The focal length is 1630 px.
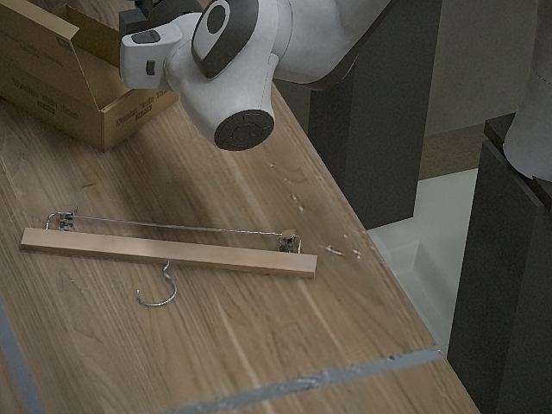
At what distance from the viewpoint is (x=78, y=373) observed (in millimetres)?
1821

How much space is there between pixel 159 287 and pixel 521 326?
558mm

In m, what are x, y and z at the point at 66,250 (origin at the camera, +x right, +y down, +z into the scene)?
(-0.250, 0.052, 1.956)

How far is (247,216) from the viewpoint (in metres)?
2.028

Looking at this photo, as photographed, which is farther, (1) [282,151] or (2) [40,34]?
(1) [282,151]

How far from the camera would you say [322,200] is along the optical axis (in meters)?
2.057

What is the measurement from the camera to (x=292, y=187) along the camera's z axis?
81.61 inches

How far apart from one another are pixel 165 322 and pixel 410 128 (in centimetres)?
86.0

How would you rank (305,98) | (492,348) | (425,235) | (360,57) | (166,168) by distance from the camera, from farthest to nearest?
(305,98) → (425,235) → (360,57) → (492,348) → (166,168)

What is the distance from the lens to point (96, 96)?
7.186 ft

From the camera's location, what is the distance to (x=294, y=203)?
6.729 feet

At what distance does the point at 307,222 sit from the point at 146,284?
226mm

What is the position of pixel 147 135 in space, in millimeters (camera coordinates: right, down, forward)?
(-169, -93, 2137)

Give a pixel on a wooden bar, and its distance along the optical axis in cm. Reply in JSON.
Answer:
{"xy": [159, 249], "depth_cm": 195.6}

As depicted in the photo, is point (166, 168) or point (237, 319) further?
point (166, 168)

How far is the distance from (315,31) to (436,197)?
3.453ft

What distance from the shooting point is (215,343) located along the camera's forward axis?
73.41 inches

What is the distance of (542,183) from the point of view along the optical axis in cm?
207.1
